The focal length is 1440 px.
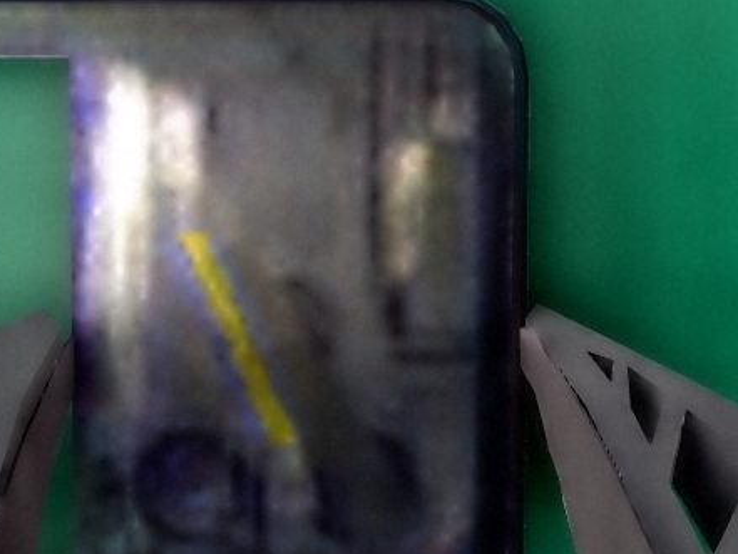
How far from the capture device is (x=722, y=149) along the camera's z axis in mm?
207

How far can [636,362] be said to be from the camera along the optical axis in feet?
0.545

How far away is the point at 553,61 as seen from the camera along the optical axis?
0.204m

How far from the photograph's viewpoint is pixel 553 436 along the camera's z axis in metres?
0.165

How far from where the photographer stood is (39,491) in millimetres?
158

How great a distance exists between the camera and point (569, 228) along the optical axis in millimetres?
207

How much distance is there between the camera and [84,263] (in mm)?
174

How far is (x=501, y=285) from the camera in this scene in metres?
0.179

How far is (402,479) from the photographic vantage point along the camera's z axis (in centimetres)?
18.0
